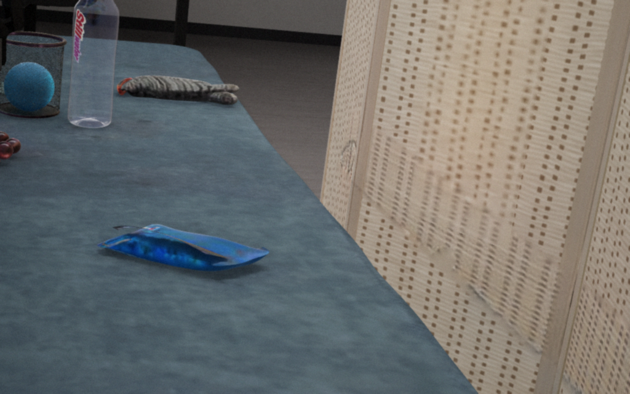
> In this photo, does the mesh pen cup at [9, 107] lie less than 60 cm from the point the shot was taken from?
(1) Yes (2) No
(2) No
> How distant is the clear water bottle at [90, 96] from the mesh pen cup at [9, 107]?
(1) 13 cm (2) 7 cm
(1) 13 cm
> How far is the clear water bottle at [90, 96] from where the picture was taken?
(1) 121 cm (2) 63 cm
(1) 121 cm
> Tell me the distance from the viewpoint to the blue packet at [148, 248].
(1) 377 cm (2) 83 cm (3) 801 cm (4) 177 cm
(2) 83 cm
> Find the real distance, not the image one, between pixel [125, 236] and pixel [33, 80].
(1) 23 cm (2) 64 cm (3) 33 cm (4) 46 cm
(4) 46 cm
> camera to pixel [33, 80] distance pls
(1) 122 cm (2) 74 cm (3) 28 cm (4) 45 cm
(1) 122 cm
> At what distance from the camera does pixel [183, 93] appear?
(1) 143 cm (2) 45 cm (3) 25 cm (4) 80 cm
(1) 143 cm
> Which sits closer to the camera, pixel [199, 240] or pixel [13, 9], in this frame?
(1) pixel [13, 9] (2) pixel [199, 240]
(2) pixel [199, 240]
